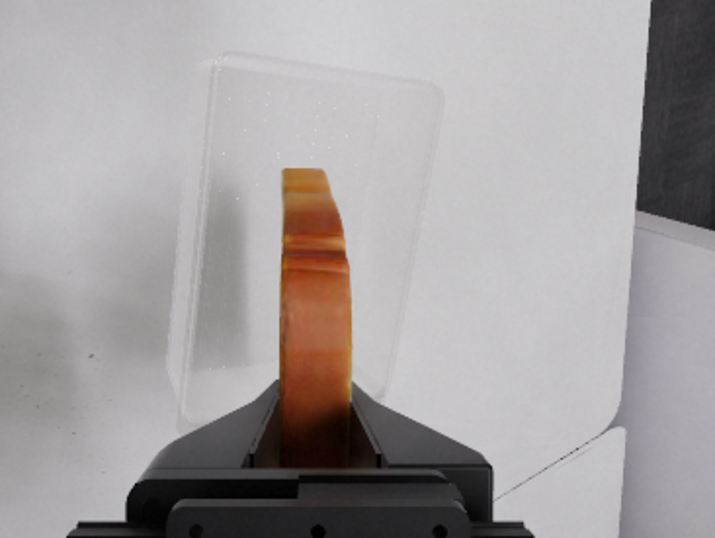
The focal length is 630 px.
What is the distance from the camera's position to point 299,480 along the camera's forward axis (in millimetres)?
119

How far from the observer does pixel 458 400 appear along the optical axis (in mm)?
519

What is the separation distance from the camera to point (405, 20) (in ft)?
1.242

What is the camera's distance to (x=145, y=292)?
0.342 meters

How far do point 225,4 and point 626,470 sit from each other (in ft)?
2.051

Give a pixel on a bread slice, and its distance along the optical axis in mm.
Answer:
(317, 376), 171 mm

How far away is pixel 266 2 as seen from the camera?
328 mm

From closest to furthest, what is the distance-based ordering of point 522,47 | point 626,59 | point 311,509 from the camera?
point 311,509 < point 522,47 < point 626,59

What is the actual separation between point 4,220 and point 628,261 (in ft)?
1.658

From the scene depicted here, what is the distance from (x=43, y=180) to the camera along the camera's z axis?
0.968ft

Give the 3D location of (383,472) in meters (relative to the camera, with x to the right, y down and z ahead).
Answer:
(0.005, 0.038, 0.121)

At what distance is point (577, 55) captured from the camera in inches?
18.43

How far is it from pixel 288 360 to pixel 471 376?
0.372 m

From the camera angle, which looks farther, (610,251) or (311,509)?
(610,251)

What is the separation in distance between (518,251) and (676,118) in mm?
1595

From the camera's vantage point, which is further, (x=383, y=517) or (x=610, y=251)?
(x=610, y=251)

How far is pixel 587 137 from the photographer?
1.650 ft

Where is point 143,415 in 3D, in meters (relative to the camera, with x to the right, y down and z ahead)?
(-0.126, 0.086, 0.366)
